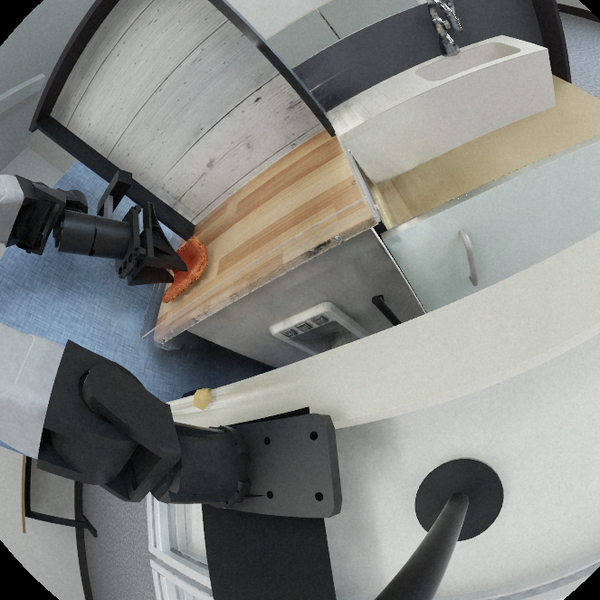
The camera sees the spot at column 240, row 476 at a depth of 166 mm.
The camera sees the folded orange towel at pixel column 193, row 248 at a depth of 395 mm.
The camera sees the spot at column 435, row 506 at a depth of 126 mm.
The camera sees the spot at column 26, row 221 at a depth of 192 mm.
The camera sees the spot at column 397, row 419 at a depth of 183 mm.
The camera sees the spot at column 204, row 501 at a depth of 145 mm.
In camera coordinates, the spot at column 476, row 209 has a depth of 271 mm.
In this image, the depth of the spot at column 390, row 485 is roughly 161 mm.
